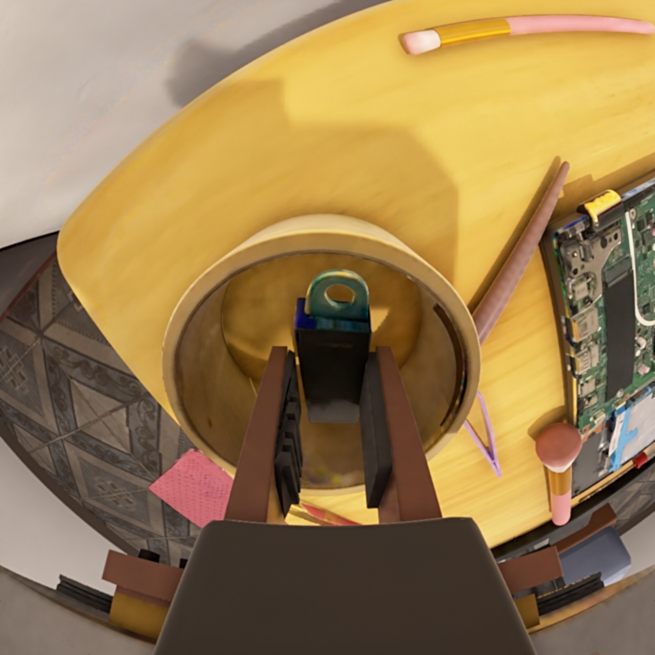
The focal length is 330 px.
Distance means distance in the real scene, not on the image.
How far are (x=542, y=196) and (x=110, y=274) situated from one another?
184 mm

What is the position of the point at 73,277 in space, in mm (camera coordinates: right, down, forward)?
(-117, -23, 119)

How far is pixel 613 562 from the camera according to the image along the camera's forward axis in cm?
62.7

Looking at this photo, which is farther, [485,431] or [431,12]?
[485,431]

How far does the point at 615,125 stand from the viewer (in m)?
0.087

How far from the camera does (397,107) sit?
0.309ft

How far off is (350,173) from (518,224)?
0.227 feet

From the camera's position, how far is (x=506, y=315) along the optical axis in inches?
5.04

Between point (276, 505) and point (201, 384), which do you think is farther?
point (201, 384)

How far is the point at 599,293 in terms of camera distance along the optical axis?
108 mm

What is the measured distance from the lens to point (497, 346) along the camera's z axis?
13.5 centimetres

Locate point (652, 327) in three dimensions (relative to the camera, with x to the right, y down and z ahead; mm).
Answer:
(177, 0, 117)

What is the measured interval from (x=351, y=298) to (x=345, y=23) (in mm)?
105

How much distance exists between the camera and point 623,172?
9.6 cm

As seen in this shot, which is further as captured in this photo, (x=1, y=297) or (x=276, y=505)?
(x=1, y=297)

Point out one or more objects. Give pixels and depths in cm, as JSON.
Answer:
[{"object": "thin pink brush", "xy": [409, 39], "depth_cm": 7.6}, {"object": "beige tape roll", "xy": [224, 406], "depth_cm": 11.2}, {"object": "black usb stick", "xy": [334, 344], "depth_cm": 8.0}, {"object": "large pink brush", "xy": [561, 442], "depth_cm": 14.1}, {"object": "purple tweezers", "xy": [490, 455], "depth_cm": 16.0}]

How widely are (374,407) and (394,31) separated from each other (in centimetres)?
12.3

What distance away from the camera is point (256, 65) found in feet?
0.285
